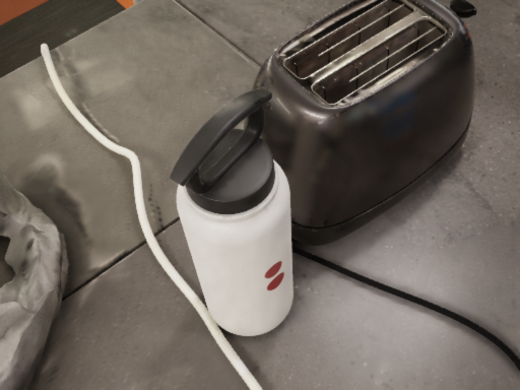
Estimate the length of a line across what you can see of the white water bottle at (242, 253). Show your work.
Actual size ≈ 8.5 cm
Opposite edges: (195, 266), (291, 240)
Size in the image = √((291 − 195)² + (266 − 240)²) = 99 px
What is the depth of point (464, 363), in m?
0.603
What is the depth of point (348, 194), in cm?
62.1
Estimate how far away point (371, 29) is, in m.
0.662
